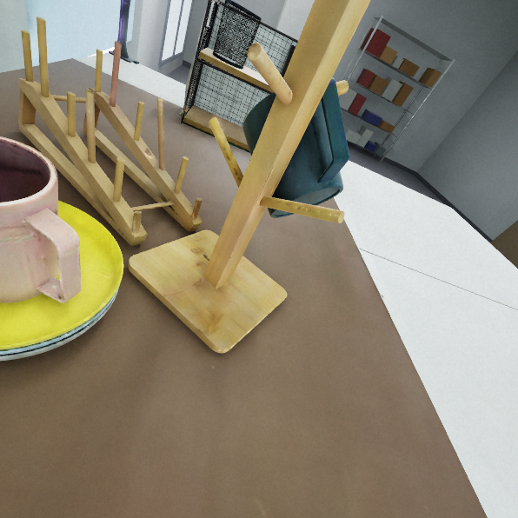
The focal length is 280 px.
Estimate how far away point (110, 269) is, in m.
0.283
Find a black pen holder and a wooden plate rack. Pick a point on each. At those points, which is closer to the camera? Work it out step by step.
Black pen holder: at (227, 60), depth ≈ 67.5 cm
Wooden plate rack: at (131, 229), depth ≈ 34.4 cm
Compare the depths: 34.4 < 67.5
Answer: wooden plate rack
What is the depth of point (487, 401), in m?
0.417
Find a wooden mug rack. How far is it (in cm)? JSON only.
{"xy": [232, 297], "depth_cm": 34.8}
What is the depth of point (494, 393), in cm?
43.8
